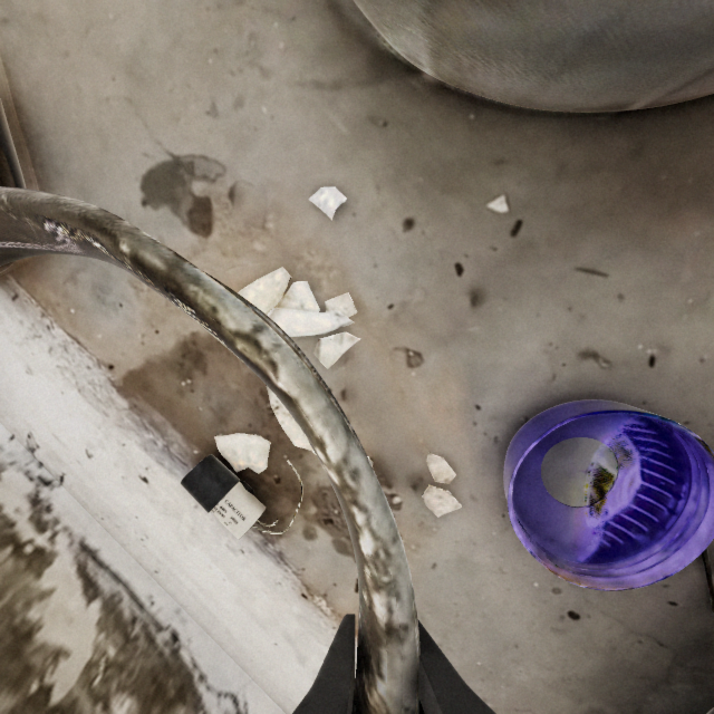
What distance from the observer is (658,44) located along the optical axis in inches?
4.26

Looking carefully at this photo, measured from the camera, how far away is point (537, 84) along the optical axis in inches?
5.68

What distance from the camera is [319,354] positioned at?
0.225 m

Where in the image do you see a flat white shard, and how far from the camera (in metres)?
(330, 346), 0.222 metres

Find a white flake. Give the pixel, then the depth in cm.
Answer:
[449,503], 22.5 cm

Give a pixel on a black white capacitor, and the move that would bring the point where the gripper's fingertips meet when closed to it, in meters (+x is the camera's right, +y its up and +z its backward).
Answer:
[238, 519], offset (-0.090, -0.030, -0.131)

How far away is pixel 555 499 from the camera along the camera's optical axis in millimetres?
210

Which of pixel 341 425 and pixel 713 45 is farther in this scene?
pixel 713 45

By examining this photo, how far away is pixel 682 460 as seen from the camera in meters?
0.188

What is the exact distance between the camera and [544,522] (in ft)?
0.700

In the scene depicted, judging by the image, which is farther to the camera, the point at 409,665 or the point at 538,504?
the point at 538,504

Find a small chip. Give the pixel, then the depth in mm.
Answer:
(326,194), 205 mm

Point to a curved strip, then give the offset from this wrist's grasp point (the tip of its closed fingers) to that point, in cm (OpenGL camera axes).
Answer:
[368, 507], offset (-0.4, 5.1, 2.8)

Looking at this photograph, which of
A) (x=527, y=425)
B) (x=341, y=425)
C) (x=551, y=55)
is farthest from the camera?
(x=527, y=425)

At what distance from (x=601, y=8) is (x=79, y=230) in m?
0.157

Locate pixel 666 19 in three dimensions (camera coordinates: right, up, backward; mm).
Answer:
(92, 100, -97)

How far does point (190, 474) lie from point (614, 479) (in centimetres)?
27.8

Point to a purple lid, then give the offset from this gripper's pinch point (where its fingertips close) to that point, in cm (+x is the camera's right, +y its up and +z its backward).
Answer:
(623, 472), offset (15.8, 1.2, -10.4)

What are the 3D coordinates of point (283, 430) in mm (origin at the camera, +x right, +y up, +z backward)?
(-53, -53, -239)

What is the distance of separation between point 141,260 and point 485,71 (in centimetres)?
16.7

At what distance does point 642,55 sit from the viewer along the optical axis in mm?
115

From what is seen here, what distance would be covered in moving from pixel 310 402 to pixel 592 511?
0.756 ft

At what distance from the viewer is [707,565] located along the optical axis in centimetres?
20.0
